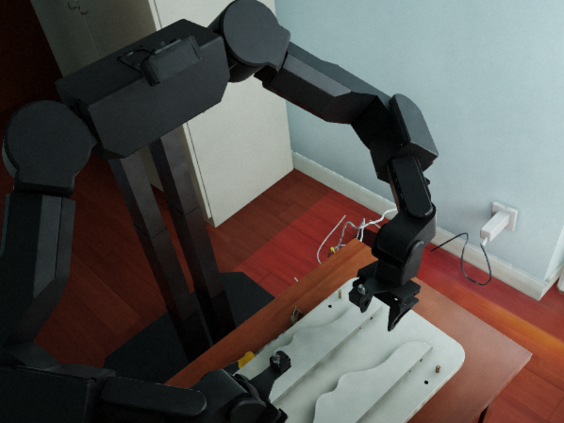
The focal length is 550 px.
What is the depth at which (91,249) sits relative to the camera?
2.479 meters

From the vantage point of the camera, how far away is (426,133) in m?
1.101

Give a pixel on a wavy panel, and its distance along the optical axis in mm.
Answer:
(364, 394), 1006 mm

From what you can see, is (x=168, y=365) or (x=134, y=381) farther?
(x=168, y=365)

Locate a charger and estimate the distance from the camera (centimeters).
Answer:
[501,215], 191.8 centimeters

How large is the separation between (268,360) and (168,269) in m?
0.335

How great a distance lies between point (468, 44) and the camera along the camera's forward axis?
169.4 centimetres

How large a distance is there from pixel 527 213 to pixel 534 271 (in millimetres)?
250

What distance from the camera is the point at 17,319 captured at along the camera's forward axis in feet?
2.495

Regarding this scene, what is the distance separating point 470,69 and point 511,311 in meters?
0.884

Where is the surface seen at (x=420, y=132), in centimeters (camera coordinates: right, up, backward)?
(26.6, 15.2, -108.4)

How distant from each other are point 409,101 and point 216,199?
1.387 meters

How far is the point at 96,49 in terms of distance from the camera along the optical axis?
2.280m

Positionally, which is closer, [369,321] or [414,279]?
[369,321]

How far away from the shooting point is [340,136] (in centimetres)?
237.4

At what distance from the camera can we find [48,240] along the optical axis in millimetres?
784

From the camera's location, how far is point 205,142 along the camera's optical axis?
7.273ft

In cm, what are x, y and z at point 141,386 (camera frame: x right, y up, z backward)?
(-19.7, -24.6, -75.7)

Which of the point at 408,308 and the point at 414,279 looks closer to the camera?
the point at 408,308
